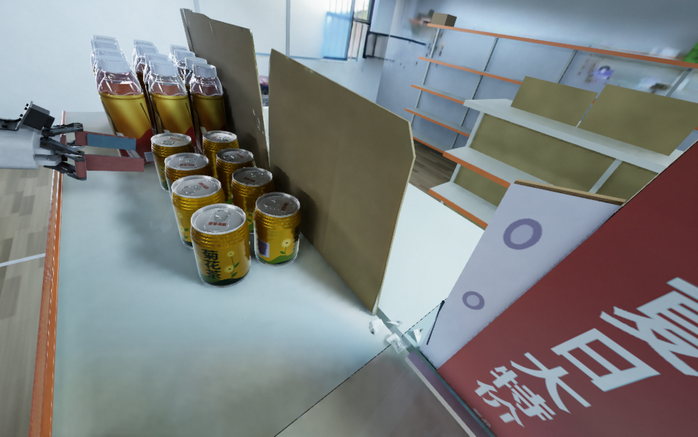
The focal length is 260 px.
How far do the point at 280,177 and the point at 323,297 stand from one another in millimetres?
225

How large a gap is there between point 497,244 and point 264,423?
24.6cm

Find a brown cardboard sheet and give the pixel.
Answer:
[333,179]

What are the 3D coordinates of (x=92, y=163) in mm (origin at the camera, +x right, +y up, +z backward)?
(-357, 76, -358)

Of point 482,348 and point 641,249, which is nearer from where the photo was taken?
point 641,249

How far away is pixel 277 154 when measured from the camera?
0.441m

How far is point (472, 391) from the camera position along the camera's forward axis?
247 mm

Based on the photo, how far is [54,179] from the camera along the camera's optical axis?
47.1 cm

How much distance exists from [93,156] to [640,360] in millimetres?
556

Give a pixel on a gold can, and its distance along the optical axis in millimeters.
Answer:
(217,243), 287 millimeters

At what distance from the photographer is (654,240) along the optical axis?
8.7cm

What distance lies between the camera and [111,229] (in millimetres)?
375

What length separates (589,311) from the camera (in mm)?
116

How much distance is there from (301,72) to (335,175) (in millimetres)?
138

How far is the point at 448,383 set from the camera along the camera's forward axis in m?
0.281

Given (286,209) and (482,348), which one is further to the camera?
(286,209)

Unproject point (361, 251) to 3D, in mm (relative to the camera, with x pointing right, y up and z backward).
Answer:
(16, -42, -324)

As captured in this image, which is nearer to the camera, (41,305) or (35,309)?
(41,305)

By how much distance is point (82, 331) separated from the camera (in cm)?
26.1
